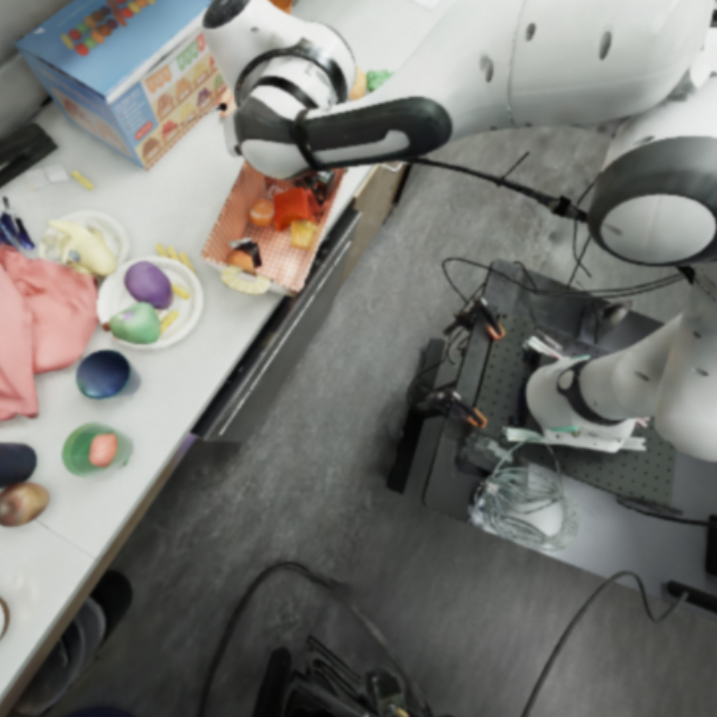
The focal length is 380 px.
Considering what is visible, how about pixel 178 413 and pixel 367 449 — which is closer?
pixel 178 413

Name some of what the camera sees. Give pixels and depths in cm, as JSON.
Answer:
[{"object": "blue play food box", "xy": [140, 49], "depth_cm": 59.6}, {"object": "dark blue bottle", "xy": [8, 459], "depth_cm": 54.0}, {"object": "red cloth", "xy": [3, 322], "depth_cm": 55.4}]

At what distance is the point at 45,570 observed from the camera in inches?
22.57

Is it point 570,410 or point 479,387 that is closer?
point 570,410

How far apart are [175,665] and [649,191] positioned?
174.6 cm

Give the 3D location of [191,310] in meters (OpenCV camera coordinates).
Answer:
(-0.313, -0.092, 0.689)

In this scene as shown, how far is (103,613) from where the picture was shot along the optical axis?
1.099 metres

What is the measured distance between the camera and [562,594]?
1541mm

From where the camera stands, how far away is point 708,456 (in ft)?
1.537

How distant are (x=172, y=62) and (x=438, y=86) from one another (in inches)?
23.45

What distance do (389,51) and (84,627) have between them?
5.414 ft

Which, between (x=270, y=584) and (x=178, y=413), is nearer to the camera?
(x=178, y=413)

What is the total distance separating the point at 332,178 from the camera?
63.3cm

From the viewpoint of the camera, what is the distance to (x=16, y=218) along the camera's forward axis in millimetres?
670

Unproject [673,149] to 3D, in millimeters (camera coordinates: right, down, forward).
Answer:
(214, -144, 264)

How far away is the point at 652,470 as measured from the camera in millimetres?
866

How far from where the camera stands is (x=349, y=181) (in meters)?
0.800

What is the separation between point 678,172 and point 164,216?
774mm
